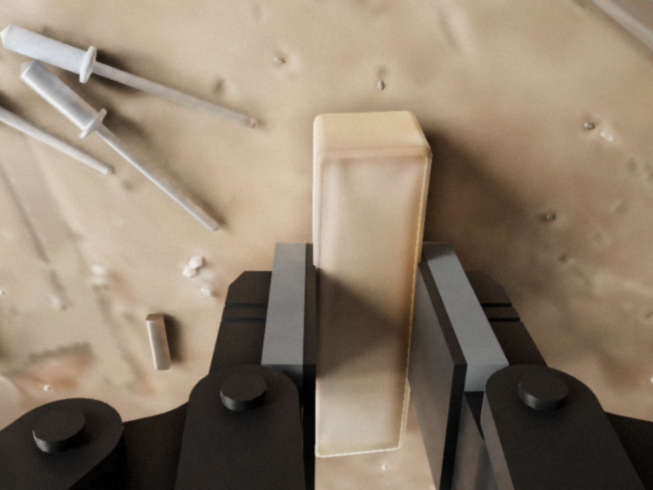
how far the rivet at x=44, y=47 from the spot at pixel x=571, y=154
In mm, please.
92 mm
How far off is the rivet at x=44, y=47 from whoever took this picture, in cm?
10.6 cm
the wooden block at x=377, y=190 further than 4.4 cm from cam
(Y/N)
Y
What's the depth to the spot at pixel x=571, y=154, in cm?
12.2 cm
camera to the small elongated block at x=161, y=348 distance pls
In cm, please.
13.5 cm
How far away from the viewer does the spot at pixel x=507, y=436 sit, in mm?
68 mm
